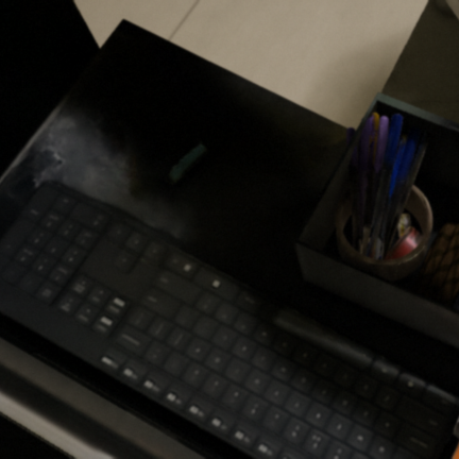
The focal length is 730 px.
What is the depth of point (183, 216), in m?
0.716
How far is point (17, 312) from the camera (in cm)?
66.5
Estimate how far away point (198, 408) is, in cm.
62.9
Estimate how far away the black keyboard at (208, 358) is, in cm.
63.6
